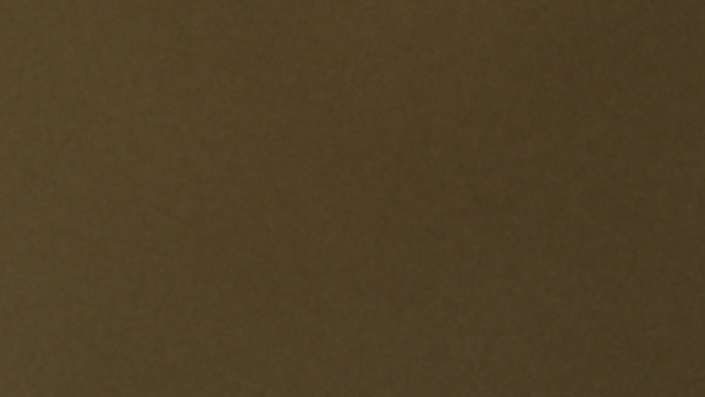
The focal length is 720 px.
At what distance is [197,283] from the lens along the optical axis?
0.535 ft

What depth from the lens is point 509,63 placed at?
9.7 cm

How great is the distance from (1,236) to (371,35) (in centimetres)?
16.4

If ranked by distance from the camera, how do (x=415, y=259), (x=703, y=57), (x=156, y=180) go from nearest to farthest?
(x=703, y=57) < (x=415, y=259) < (x=156, y=180)

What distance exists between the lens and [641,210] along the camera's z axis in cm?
8.9

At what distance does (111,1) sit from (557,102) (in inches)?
4.14

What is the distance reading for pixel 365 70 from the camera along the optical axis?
11.5 centimetres

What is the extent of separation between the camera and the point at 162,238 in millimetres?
168

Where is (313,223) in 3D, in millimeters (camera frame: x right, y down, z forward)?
(-7, 5, 132)

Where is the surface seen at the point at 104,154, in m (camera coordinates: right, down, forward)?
(-0.058, -0.010, 0.175)

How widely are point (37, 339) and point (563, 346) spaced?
18.2 cm

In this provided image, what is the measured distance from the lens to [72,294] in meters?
0.206

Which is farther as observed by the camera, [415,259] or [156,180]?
[156,180]

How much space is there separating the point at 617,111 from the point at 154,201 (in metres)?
0.111

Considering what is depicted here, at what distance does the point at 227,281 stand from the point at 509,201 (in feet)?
0.243

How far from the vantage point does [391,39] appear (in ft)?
0.360

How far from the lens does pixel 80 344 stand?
0.692ft

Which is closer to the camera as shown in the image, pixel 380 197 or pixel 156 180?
pixel 380 197

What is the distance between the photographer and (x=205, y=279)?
6.31 inches

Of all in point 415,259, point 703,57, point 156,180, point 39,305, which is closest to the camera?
point 703,57

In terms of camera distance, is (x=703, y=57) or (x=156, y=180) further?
(x=156, y=180)

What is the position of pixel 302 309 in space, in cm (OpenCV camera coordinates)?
(-0.9, 2.2, 14.0)
